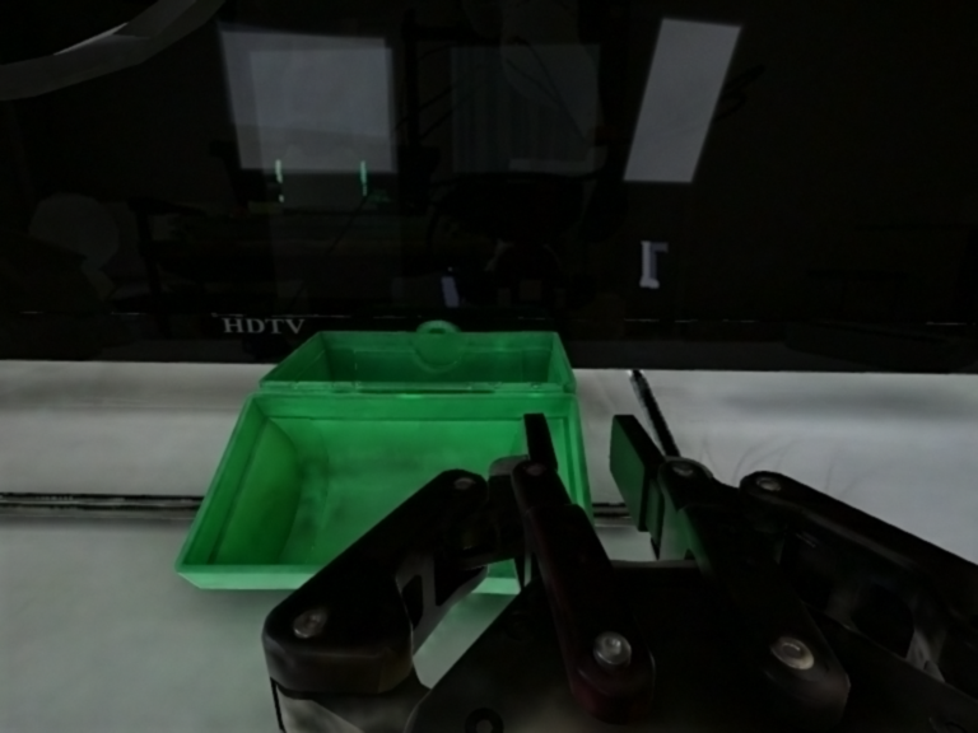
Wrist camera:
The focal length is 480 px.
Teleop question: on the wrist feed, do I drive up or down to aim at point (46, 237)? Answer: Up.
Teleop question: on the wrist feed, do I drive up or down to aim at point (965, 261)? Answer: Up.
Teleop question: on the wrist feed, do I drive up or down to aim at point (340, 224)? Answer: Up.
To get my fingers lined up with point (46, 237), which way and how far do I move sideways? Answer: Left 28.6 cm.
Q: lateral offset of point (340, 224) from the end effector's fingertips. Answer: Left 11.6 cm.
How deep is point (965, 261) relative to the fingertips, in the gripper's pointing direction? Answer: 12.0 cm.
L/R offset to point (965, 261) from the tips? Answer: Right 23.1 cm.
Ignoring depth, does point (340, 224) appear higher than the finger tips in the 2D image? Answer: Yes.
